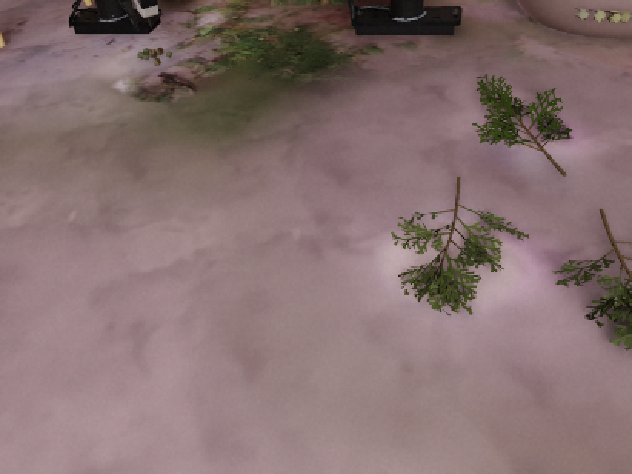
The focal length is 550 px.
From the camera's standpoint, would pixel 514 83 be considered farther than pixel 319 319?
Yes

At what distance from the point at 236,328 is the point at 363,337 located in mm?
127

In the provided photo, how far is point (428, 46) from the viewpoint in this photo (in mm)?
984

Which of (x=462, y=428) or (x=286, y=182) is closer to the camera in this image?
(x=462, y=428)

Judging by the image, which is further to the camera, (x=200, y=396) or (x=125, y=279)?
(x=125, y=279)

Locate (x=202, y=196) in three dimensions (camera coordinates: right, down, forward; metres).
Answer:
(-0.150, -0.054, 0.708)

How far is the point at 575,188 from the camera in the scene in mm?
672

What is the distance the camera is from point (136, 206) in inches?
27.58

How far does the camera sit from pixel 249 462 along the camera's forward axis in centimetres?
44.5

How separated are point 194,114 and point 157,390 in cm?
50.2

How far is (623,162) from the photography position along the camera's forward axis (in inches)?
27.68

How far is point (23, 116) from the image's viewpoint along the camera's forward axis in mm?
905

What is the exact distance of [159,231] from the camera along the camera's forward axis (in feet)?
2.17

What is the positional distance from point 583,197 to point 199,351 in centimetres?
47.2

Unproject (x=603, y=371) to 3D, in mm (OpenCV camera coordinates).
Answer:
(247, 116, 491)

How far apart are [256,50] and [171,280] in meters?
0.59

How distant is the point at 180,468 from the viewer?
444 mm
